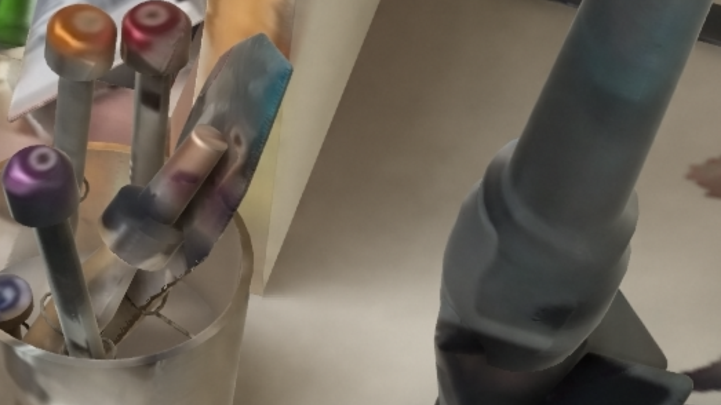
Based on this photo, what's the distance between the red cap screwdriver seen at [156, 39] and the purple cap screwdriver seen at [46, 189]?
6.8 cm

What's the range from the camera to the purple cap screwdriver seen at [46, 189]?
109.1 cm

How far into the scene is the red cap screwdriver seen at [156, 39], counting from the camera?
113.9 cm

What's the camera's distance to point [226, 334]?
115.7 cm

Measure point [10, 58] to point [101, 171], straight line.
5.5 cm

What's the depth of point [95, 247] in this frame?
122.1 cm

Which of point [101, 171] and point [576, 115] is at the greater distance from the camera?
point [101, 171]

